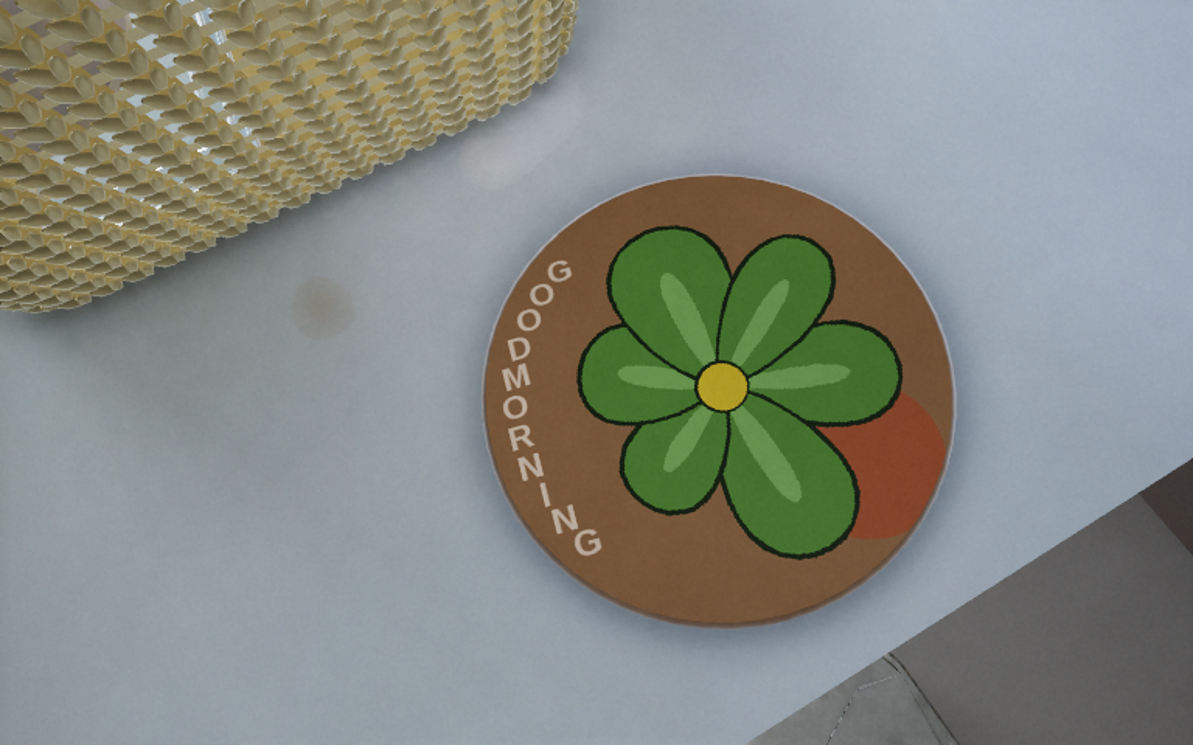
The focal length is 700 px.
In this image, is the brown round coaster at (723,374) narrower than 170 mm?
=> yes
